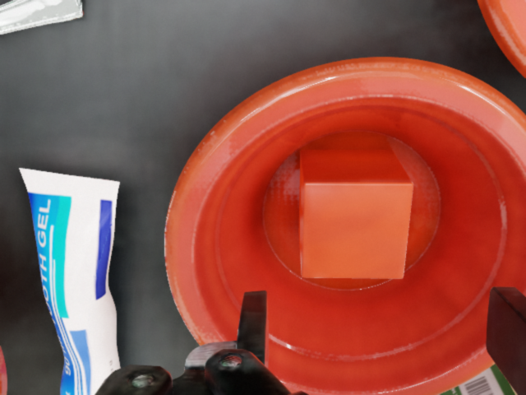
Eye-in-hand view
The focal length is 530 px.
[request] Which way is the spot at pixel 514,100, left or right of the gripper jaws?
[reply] right
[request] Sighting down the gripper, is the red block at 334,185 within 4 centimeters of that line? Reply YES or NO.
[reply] YES
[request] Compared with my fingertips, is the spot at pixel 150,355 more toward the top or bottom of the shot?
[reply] bottom
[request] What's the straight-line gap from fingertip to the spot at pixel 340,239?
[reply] roughly 6.7 centimeters
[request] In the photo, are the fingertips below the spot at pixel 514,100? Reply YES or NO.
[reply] YES
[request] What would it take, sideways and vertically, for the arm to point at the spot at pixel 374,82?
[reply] right 0.7 centimeters, up 6.7 centimeters
